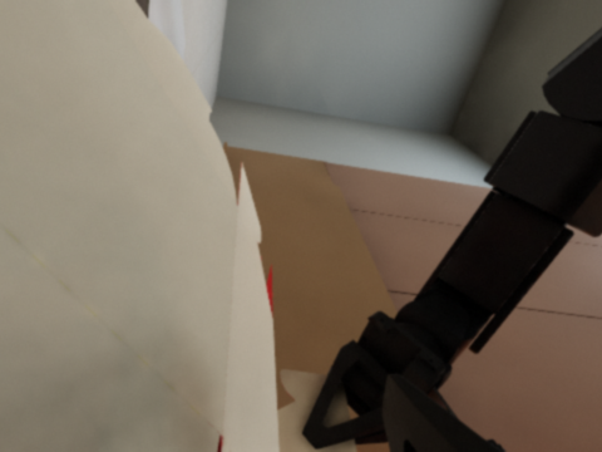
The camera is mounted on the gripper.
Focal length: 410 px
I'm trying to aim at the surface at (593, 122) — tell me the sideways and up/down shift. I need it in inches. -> right 11.2 inches and up 1.0 inches
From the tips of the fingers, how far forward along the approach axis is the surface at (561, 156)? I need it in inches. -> 10.3 inches
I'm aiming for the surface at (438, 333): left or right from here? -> right
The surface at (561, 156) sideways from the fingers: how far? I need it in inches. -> right 10.5 inches
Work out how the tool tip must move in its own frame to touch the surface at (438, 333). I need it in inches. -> right 6.5 inches, down 5.7 inches and forward 8.2 inches
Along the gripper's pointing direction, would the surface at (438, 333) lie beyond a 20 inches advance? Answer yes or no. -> no
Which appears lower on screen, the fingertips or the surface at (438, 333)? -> the fingertips
